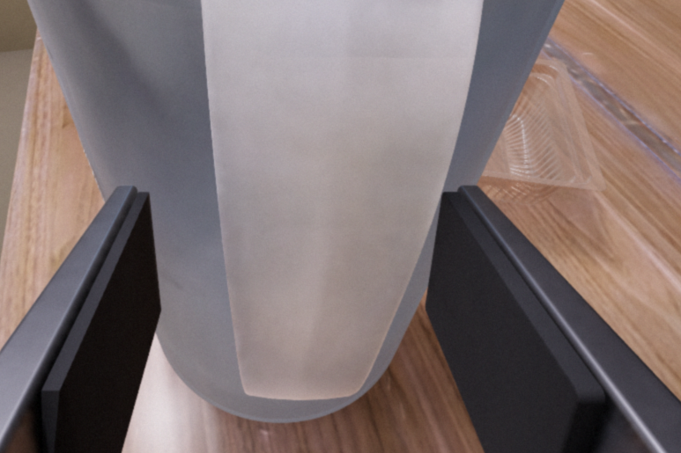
Query: Along the approach vector, what's the offset from the TCP to the spot at pixel <665, 192> in metres? Number only.
Result: 0.244
Query: In the tool frame, what's the up-or-down component of the offset to the spot at pixel <32, 253> from the tool axis in metres?
Result: 0.121 down
Query: I'm aiming for the spot at pixel <50, 211>: left or right from here?
Result: left
Query: remaining gripper advance to the spot at pixel <50, 211> in metres? Number only.
Result: 0.225
Query: What lateral offset do the fingertips have to make up to be aligned with the spot at pixel <32, 253> in metres?
Result: 0.150 left
Query: Left of the end effector or right of it, where's the spot at pixel <665, 192>?
Result: right
Query: Camera-to-spot at pixel <32, 253> range in metres? Number only.
Result: 0.336
